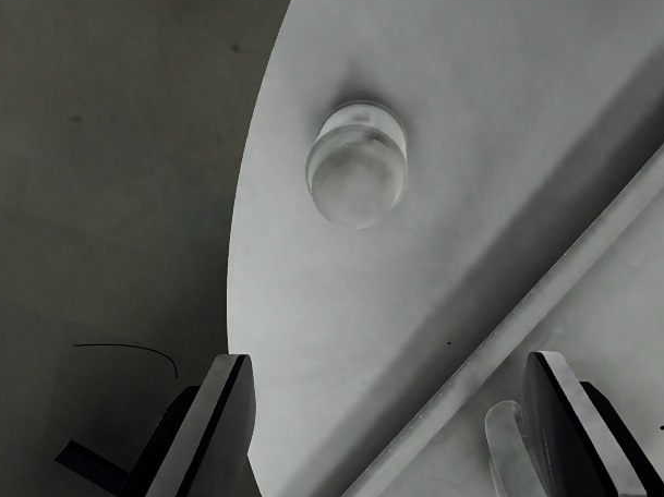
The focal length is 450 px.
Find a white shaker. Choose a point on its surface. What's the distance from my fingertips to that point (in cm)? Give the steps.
Where the fingertips would meet: pixel (388, 358), depth: about 11.4 cm
White shaker: pixel (362, 185), depth: about 15.0 cm
Ahead = object depth - fingertip depth = 15.0 - 11.4 = 3.6 cm
Right of the fingertips: about -0.7 cm
Down from the fingertips: about -4.4 cm
Distance = sqrt(ahead^2 + right^2 + down^2) = sqrt(3.6^2 + (-0.7)^2 + (-4.4)^2) = 5.7 cm
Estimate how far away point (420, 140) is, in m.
0.218
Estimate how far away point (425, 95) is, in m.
0.211
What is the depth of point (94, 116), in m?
0.954
